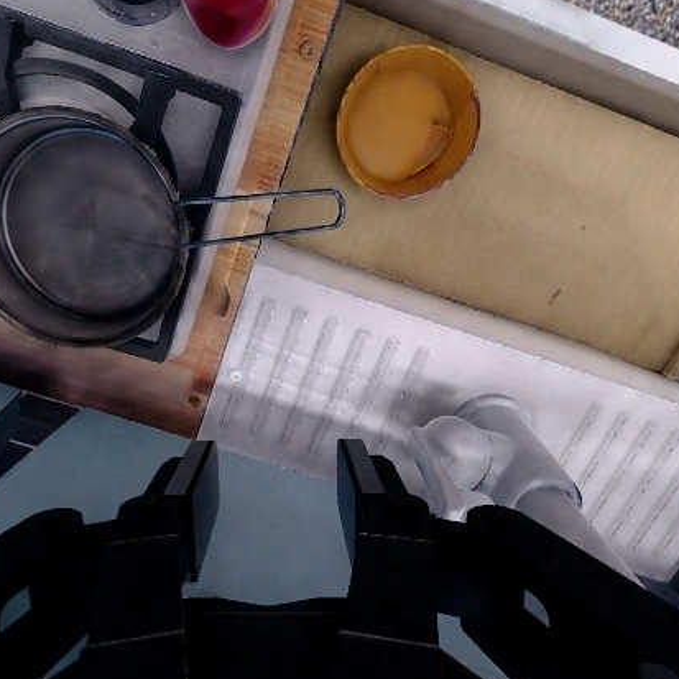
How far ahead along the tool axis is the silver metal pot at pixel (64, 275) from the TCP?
approx. 11.4 cm
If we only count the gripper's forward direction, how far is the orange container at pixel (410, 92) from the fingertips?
approx. 22.2 cm
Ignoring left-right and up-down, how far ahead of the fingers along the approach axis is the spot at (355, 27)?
approx. 21.8 cm
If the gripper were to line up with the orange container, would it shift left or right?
right
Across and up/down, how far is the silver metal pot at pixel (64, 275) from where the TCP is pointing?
10.3 cm left and 4.9 cm up
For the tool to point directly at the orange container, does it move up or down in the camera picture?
up
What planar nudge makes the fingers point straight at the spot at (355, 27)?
4.2 cm right and 18.9 cm up
